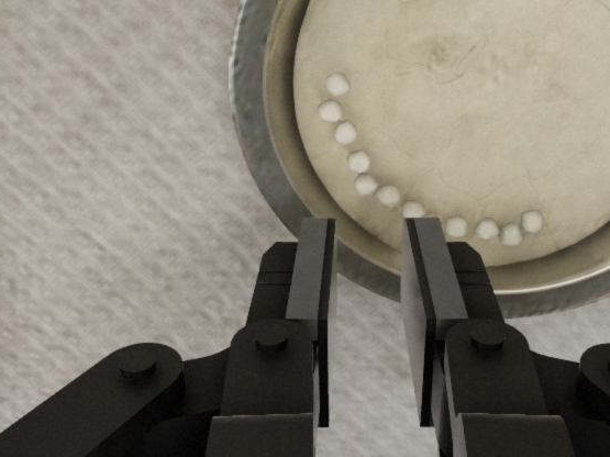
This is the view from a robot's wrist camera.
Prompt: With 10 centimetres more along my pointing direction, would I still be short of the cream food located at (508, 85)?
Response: no

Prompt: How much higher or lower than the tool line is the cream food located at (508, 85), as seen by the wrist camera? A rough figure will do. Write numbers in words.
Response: two centimetres up

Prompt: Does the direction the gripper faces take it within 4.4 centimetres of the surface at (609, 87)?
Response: no

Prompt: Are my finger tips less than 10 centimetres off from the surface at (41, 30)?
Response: no

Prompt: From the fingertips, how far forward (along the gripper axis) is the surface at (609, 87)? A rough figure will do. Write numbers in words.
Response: seven centimetres

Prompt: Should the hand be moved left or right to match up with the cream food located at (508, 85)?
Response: right

